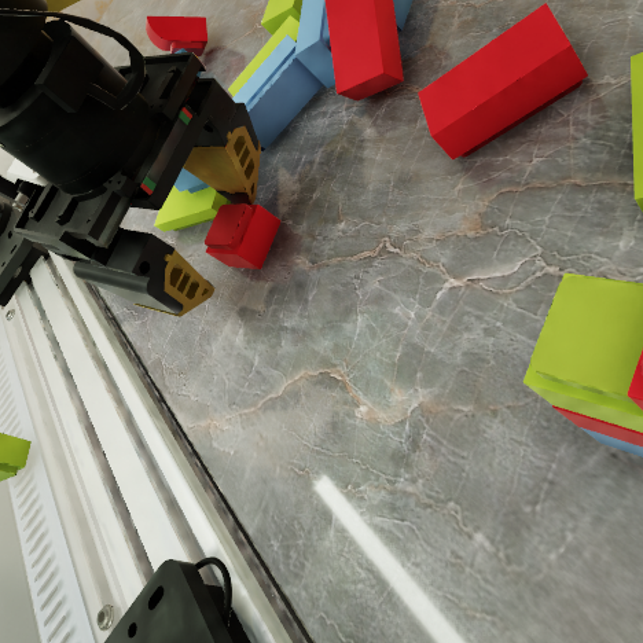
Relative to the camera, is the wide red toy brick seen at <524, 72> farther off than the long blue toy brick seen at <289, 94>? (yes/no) no
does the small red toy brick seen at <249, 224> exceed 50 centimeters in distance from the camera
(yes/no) no
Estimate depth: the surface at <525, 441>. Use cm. around 21.4 centimeters
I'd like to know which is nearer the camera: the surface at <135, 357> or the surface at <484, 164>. the surface at <484, 164>
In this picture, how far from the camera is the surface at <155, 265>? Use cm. around 28.5 centimeters
